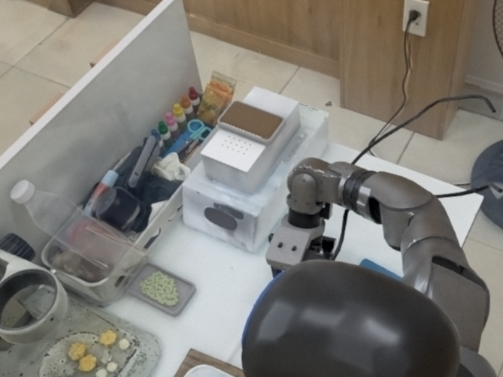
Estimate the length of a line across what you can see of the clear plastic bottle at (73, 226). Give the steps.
Actual span: about 5.3 cm
Edges: (63, 243), (84, 211)
Span in the image = sqrt((84 - 63)^2 + (243 - 211)^2) = 38 px
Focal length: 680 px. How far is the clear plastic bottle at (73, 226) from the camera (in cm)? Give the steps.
Depth = focal length * actual span / span in the image = 680 * 5.3 / 38 = 94.8 cm
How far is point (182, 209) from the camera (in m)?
1.13
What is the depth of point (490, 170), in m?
2.04
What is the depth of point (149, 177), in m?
1.11
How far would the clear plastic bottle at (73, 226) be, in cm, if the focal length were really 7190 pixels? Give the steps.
Depth = focal length * actual span / span in the image = 7190 * 5.3 / 38 = 1002.8 cm
